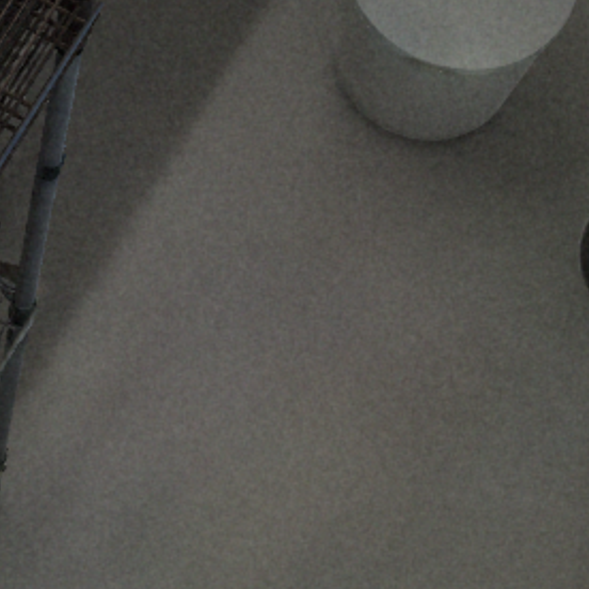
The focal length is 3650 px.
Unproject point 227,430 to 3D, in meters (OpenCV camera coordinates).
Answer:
(-0.094, 0.190, 5.128)

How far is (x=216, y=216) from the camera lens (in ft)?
17.194

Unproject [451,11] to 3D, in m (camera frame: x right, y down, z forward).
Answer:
(0.217, -0.390, 5.035)

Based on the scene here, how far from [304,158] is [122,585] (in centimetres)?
69.8

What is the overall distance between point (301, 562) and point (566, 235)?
638mm

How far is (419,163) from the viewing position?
5.312m

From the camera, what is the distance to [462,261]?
5265 mm

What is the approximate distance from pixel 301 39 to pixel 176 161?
10.81 inches

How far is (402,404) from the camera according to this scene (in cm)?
517.6

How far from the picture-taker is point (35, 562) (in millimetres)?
5024

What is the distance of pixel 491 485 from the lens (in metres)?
5.150

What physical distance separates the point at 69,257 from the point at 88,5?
1.646 meters

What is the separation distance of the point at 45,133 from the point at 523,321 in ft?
4.887

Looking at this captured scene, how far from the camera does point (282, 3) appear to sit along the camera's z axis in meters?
5.375

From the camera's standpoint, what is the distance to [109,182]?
5.238m

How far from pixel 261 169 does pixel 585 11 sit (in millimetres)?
562

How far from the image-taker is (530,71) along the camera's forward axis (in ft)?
17.676

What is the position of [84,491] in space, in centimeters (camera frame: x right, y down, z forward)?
(-29.1, 27.4, 506.9)
